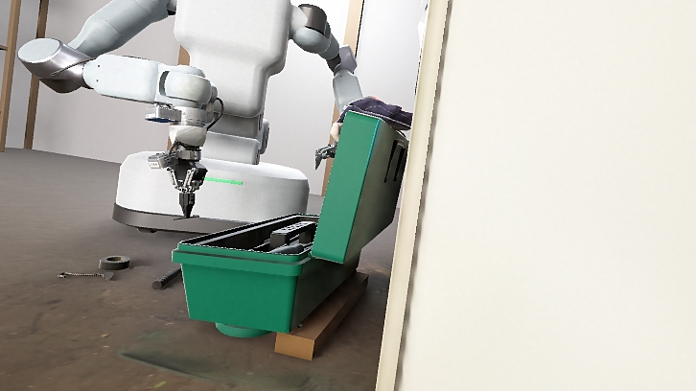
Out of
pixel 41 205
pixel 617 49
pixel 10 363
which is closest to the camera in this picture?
pixel 617 49

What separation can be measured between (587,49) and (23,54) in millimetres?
1131

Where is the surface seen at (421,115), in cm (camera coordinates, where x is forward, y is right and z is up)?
(25.3, 5.6, 6.0)

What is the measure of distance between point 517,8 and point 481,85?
59mm

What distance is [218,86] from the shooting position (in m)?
1.034

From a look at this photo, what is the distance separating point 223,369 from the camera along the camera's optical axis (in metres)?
0.547

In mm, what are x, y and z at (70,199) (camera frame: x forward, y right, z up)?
(1615, -1146, -12)

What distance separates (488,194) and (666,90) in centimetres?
14.4

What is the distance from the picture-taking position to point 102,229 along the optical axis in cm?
122.0

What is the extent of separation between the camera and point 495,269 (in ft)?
0.856

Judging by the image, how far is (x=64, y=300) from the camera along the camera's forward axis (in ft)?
2.345

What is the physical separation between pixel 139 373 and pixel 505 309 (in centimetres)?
49.2

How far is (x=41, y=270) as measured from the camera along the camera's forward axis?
839 millimetres

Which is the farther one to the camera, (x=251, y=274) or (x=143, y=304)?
(x=143, y=304)

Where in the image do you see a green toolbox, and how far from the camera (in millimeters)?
(366, 183), 532 millimeters

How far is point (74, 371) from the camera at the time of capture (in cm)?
50.3

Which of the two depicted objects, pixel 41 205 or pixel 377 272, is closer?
pixel 377 272

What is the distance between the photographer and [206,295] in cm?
62.1
